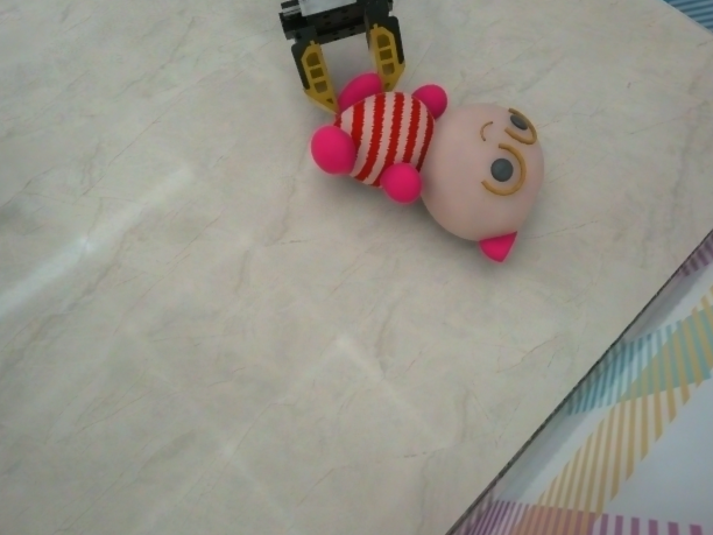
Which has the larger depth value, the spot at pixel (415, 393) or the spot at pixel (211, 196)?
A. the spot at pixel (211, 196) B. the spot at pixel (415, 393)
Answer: A
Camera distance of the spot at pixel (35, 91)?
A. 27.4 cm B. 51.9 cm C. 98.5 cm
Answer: B
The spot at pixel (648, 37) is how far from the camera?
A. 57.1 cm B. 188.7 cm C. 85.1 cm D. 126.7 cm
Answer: A
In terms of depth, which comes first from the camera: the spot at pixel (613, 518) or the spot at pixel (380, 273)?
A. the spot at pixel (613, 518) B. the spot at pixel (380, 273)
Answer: A
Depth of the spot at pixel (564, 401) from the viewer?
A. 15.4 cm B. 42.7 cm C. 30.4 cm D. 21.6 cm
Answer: B
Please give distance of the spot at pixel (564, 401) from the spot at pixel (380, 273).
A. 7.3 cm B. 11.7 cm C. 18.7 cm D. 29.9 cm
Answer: C
